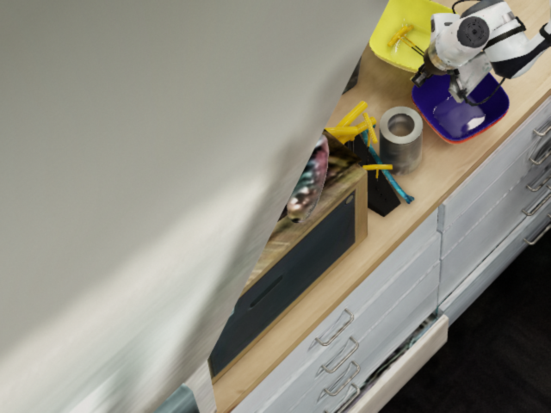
Prompt: What distance is pixel [450, 287] from the camera at? Reply in plain English.
Response: In this image, the depth of pixel [450, 287] is roughly 16.7 feet.

Prompt: Give the depth of the drawer at pixel [308, 368] relative to the camera. Reply in plain English.
Response: The range from the camera to the drawer at pixel [308, 368] is 15.1 feet.

Prompt: What is the direct line distance between the hex key at pixel [349, 120] and pixel [395, 393]? Reply in plain English.
Response: The hex key at pixel [349, 120] and pixel [395, 393] sit about 3.4 feet from each other.

Prompt: Find which of pixel [530, 262] and the hex key at pixel [349, 120] lies farther from the camera. Reply in plain English.
Response: Looking at pixel [530, 262] and the hex key at pixel [349, 120], the one further back is pixel [530, 262].

Prompt: From the camera, how far is the metal cylinder at pixel [406, 135]? Reply in plain English.
Response: The estimated depth of the metal cylinder at pixel [406, 135] from the camera is 15.0 feet.

Prompt: pixel [395, 393] further than 7.7 feet from cam
Return a boolean.
Response: True

Prompt: In this picture, how far from the camera is pixel [361, 289]? Reply in plain English.
Response: From the lens, pixel [361, 289] is about 15.0 feet away.

